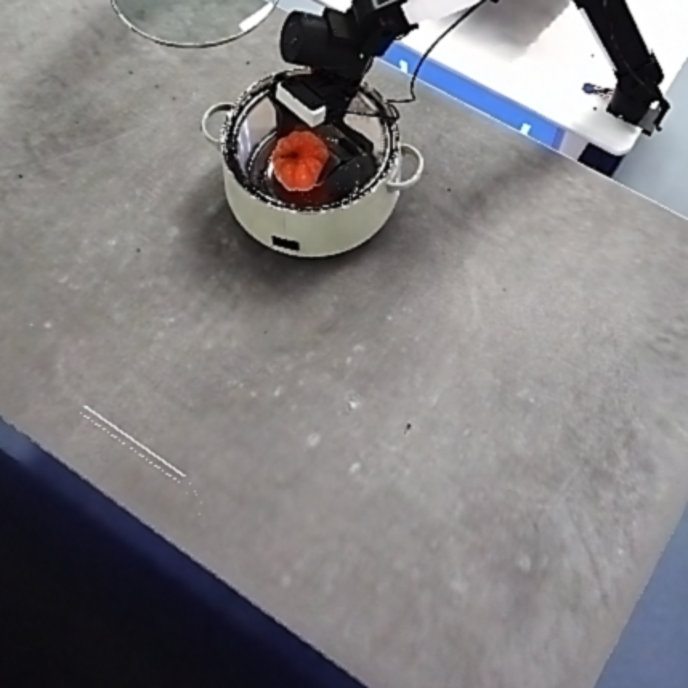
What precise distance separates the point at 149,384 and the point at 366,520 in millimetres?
332

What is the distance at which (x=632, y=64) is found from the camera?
1.218 metres

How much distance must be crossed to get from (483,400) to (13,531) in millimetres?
1136

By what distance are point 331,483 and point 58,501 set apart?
3.149ft

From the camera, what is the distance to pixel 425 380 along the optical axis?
119.5cm

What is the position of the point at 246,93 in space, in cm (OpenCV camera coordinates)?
(-13.4, -34.2, 121.7)

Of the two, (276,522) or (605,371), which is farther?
(605,371)

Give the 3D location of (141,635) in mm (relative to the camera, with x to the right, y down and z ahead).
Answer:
(-387, 557, 1798)

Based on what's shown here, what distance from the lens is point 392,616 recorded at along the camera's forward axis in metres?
1.080

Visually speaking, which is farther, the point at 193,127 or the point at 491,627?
the point at 193,127

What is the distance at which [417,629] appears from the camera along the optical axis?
107.4 centimetres

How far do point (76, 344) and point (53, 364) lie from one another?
0.128 ft

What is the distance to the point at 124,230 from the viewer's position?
1287mm

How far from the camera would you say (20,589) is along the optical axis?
72.15 inches

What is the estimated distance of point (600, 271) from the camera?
1.259 meters

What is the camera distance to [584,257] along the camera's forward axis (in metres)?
1.268

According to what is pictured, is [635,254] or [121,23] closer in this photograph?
[635,254]

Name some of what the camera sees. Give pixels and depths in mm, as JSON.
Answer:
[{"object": "orange pumpkin", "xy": [302, 148], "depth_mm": 1190}]
